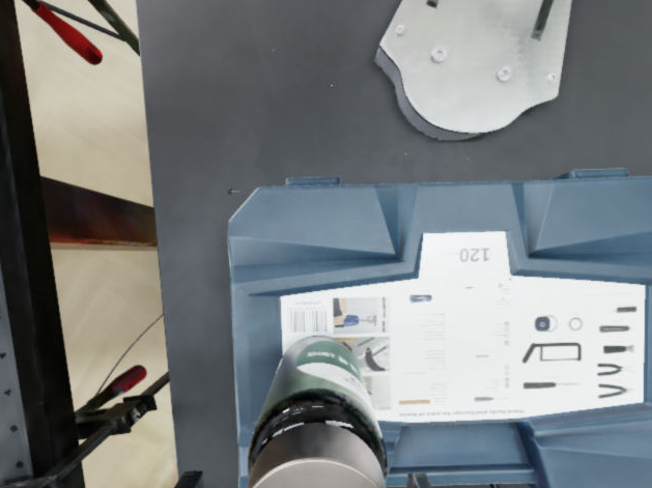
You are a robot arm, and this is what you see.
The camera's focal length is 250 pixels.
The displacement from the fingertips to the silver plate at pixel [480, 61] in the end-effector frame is 17 centimeters right, 29 centimeters up and 16 centimeters forward.
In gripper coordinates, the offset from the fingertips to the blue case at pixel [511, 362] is 16 centimeters right, 1 centimeter up and 10 centimeters forward.
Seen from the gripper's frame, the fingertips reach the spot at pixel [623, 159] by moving 34 centimeters right, 20 centimeters up and 18 centimeters forward.
